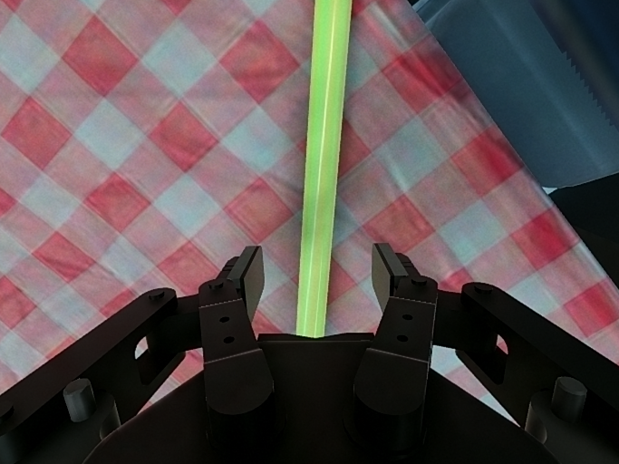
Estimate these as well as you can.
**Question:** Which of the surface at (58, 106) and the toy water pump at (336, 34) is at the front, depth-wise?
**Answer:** the toy water pump at (336, 34)

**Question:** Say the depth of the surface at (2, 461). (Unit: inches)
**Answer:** 2.4 inches

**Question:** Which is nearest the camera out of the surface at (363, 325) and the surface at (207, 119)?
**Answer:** the surface at (207, 119)

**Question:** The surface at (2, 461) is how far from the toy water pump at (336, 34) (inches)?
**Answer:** 7.0 inches

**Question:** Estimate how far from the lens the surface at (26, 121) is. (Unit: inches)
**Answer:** 7.5 inches

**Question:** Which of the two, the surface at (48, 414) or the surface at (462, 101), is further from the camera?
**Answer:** the surface at (462, 101)

